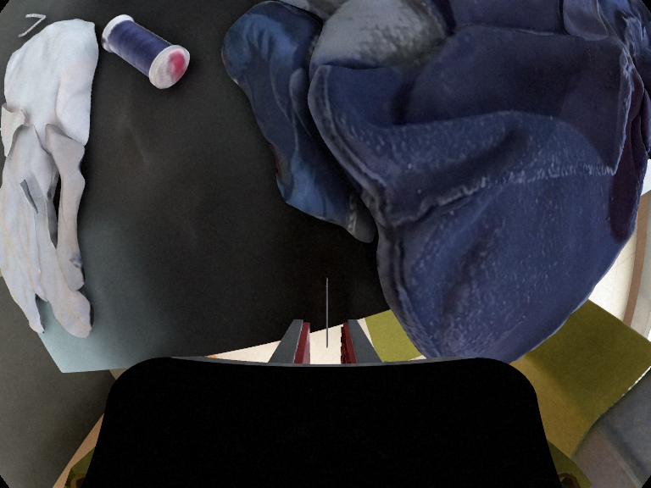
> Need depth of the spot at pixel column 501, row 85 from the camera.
The spot at pixel column 501, row 85 is at a depth of 88 millimetres.
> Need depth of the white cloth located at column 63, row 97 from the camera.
The white cloth located at column 63, row 97 is at a depth of 91 millimetres.
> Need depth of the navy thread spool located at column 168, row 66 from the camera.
The navy thread spool located at column 168, row 66 is at a depth of 94 millimetres.
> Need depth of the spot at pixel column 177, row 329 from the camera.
The spot at pixel column 177, row 329 is at a depth of 148 millimetres.
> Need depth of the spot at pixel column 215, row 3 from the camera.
The spot at pixel column 215, row 3 is at a depth of 98 millimetres.
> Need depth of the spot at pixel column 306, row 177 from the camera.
The spot at pixel column 306, row 177 is at a depth of 113 millimetres.
